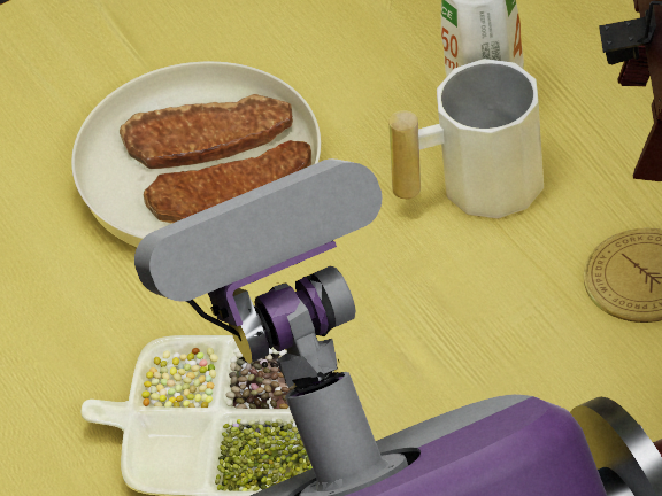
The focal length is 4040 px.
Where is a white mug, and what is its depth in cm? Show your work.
Pixel: (505, 157)
Opposite edges: (389, 145), (541, 135)
Span in the image = √((541 - 389)² + (145 - 135)²) = 152 px
Physical span ≈ 12.4 cm
Distance = focal length · physical span / span in the image = 4040 · 12.4 / 152 = 329.6 cm
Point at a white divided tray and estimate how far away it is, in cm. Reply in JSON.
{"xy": [189, 467], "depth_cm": 316.8}
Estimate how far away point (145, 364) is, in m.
3.230
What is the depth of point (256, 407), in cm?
319.1
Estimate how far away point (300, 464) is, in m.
3.144
